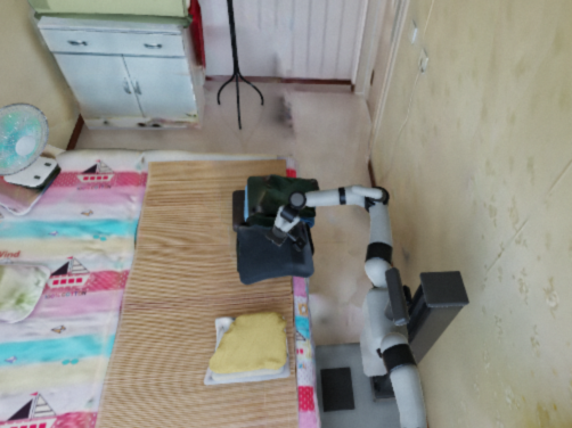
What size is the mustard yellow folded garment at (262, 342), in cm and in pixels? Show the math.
Real span ≈ 25.8 cm
Endpoints: (220, 342), (286, 342)
Apparent span = 286 - 220 = 66 px
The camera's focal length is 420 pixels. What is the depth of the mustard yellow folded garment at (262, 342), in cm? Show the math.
Distance from the camera = focal length × real span / apparent span = 420 × 25.8 / 66 = 164.2 cm
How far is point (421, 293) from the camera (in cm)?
131.3
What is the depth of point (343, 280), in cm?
260.1
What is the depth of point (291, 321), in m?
1.827
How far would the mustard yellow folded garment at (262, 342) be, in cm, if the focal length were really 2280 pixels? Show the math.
Distance from the camera = focal length × real span / apparent span = 2280 × 25.8 / 66 = 891.3 cm
